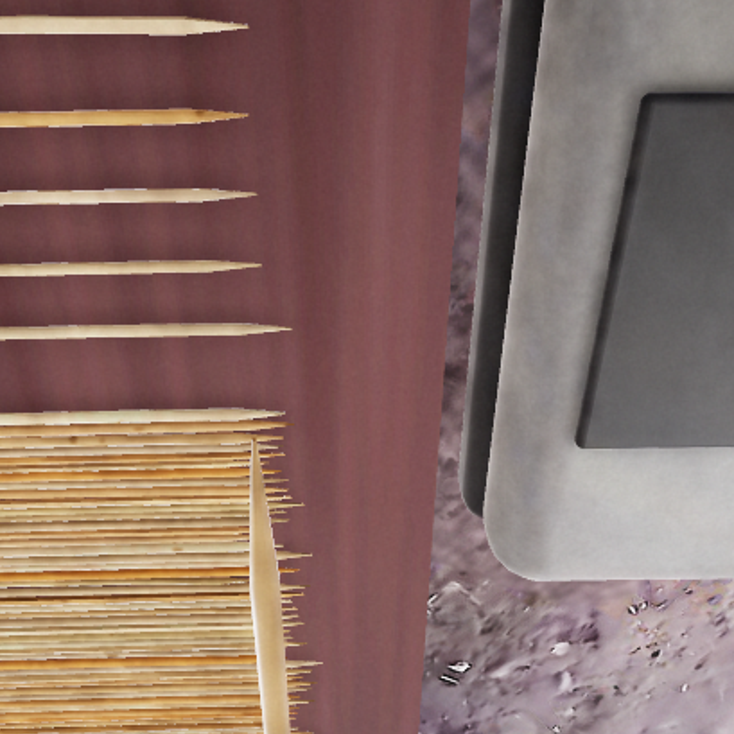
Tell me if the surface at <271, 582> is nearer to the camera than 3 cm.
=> no
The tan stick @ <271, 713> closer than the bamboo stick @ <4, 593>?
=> yes
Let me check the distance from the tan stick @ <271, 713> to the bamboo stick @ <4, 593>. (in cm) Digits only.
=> 25.9
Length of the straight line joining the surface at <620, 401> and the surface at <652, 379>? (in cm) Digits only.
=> 2.1
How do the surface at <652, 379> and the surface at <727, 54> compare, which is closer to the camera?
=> surface at <727, 54>
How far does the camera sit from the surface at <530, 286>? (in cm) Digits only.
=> 44.4
